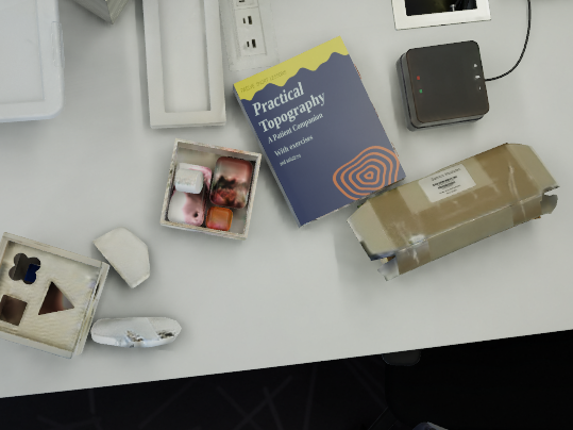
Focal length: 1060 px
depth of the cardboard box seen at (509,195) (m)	1.57
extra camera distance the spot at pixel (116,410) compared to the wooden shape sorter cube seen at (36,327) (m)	0.86
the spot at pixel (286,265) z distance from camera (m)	1.64
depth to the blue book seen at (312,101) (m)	1.62
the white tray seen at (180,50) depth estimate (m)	1.64
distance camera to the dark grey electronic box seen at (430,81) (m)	1.61
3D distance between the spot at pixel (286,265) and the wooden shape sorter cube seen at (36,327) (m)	0.39
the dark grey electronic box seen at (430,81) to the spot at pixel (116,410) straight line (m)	1.13
